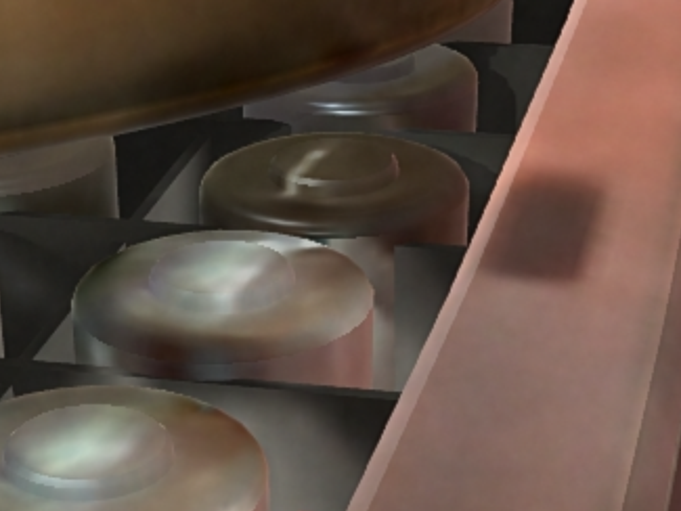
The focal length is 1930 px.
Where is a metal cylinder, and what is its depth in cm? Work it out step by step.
Location: (277, 310)
Endpoints: (73, 298), (372, 312)
Size in the image = √((372 - 73)² + (312 - 298)²) = 299 px
Real size ≈ 3.3 cm
Distance = focal length · real size / size in the image = 1930 · 3.3 / 299 = 21.3 cm
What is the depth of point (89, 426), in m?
0.182
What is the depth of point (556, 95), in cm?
14.9
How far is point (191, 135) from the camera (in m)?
0.272
